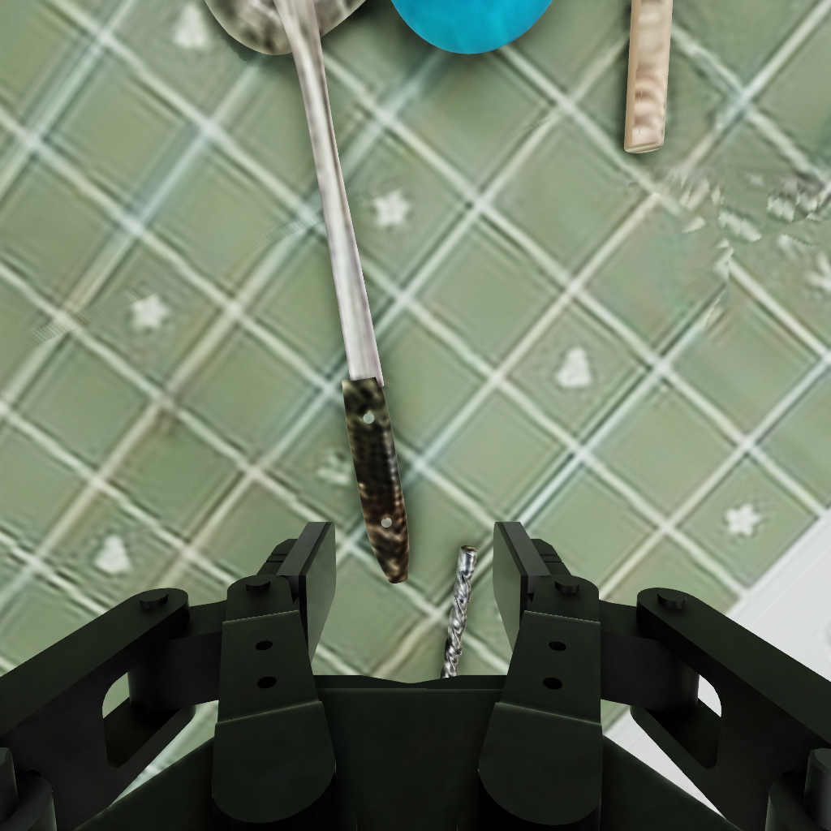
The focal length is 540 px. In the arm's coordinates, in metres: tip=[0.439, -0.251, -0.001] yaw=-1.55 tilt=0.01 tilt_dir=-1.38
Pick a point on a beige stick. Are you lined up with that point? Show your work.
Beige stick: at (637, 136)
Spot straight below the gripper: (412, 480)
Offset right in the picture ~ 0.083 m
Offset up in the picture ~ 0.134 m
Picture right, in the arm's axes = (cos(yaw), sin(yaw)) = (cos(-1.55), sin(-1.55)) = (0.021, -1.000)
Picture up, in the arm's axes = (-sin(yaw), cos(yaw)) = (1.000, 0.021)
Move = offset right * picture right + offset up * picture up = 0.083 * (0.021, -1.000) + 0.134 * (1.000, 0.021) = (0.136, -0.080) m
Goal = tip + move = (0.439, -0.251) + (0.136, -0.080) = (0.575, -0.331) m
Distance to move = sqrt(0.136**2 + (-0.080)**2) = 0.158 m
Lined up (within 0.02 m)? 0.158 >= 0.02, so no
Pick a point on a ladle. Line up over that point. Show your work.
Ladle: at (270, 27)
Spot straight below the gripper: (412, 480)
Offset right in the picture ~ -0.049 m
Offset up in the picture ~ 0.165 m
Picture right, in the arm's axes = (cos(yaw), sin(yaw)) = (cos(-1.55), sin(-1.55)) = (0.021, -1.000)
Picture up, in the arm's axes = (-sin(yaw), cos(yaw)) = (1.000, 0.021)
Move = offset right * picture right + offset up * picture up = -0.049 * (0.021, -1.000) + 0.165 * (1.000, 0.021) = (0.164, 0.052) m
Goal = tip + move = (0.439, -0.251) + (0.164, 0.052) = (0.603, -0.199) m
Distance to move = sqrt(0.164**2 + 0.052**2) = 0.172 m
Lined up already (within 0.02 m)? 0.172 >= 0.02, so no
